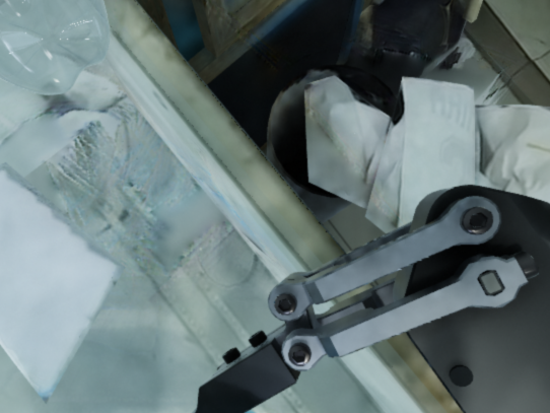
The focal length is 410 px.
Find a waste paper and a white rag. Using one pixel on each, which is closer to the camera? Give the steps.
Waste paper: pixel (342, 148), depth ≈ 52.5 cm
White rag: pixel (40, 277), depth ≈ 17.5 cm
Depths: 17.5 < 52.5
Answer: white rag
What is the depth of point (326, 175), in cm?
51.5
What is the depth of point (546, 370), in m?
0.088
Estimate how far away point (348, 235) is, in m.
0.984
